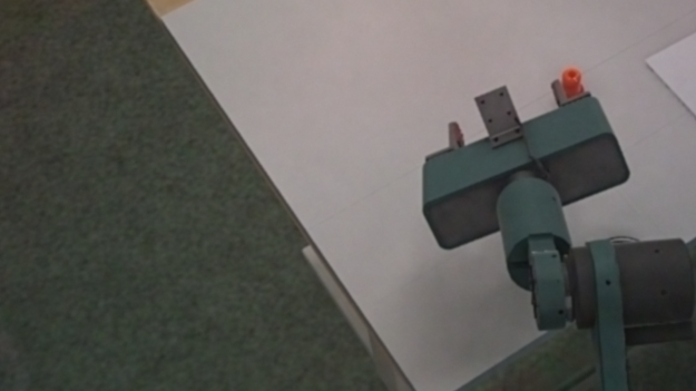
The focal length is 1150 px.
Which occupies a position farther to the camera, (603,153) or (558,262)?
(603,153)

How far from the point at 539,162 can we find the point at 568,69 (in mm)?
232

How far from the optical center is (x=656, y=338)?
0.725 m

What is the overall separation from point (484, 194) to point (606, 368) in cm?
19.1

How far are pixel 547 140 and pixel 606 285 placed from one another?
18.4 cm

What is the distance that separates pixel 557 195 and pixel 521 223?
0.204 ft

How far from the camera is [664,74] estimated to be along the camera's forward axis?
107.8 cm

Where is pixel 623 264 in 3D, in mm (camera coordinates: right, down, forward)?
(172, 43, 713)

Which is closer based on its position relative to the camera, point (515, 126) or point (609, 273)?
point (609, 273)

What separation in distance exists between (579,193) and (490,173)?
0.069 m

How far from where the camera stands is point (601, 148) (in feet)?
2.757

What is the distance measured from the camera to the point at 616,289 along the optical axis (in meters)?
0.707

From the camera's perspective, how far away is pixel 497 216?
0.870 metres

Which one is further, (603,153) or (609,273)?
(603,153)

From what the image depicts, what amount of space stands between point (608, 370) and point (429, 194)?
219 mm

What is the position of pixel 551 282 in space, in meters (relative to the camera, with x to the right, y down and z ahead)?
(0.128, 0.054, 0.715)

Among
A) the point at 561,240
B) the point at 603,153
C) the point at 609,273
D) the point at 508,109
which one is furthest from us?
the point at 508,109

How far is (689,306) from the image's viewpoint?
71.1 cm

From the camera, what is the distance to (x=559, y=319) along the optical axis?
2.363 ft

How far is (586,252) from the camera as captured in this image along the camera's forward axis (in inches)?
28.52

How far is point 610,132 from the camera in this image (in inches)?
32.93

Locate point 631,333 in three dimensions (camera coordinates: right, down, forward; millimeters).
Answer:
(181, 88, 726)

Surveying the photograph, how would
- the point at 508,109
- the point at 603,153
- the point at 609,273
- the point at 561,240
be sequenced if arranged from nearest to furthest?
1. the point at 609,273
2. the point at 561,240
3. the point at 603,153
4. the point at 508,109
